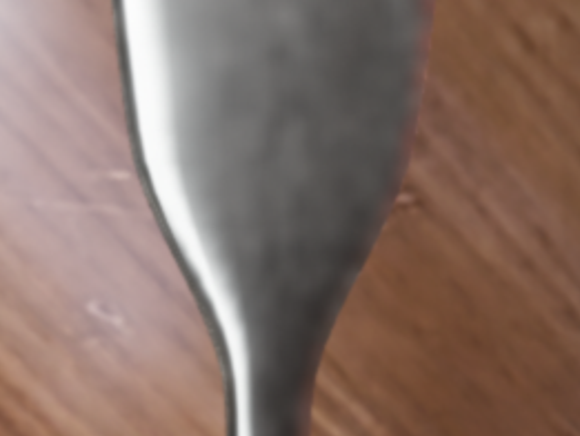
**Can you tell how far the fork at 270,105 is from the camera? Round it. Don't use digits.**
Ten centimetres

**Measured from the camera, is the spot at 85,385 farther than the spot at 292,52? Yes or no?**
Yes

**What is the direct line distance between the spot at 292,52 and the spot at 561,205? Round it. Don't use digits.**
Fifteen centimetres

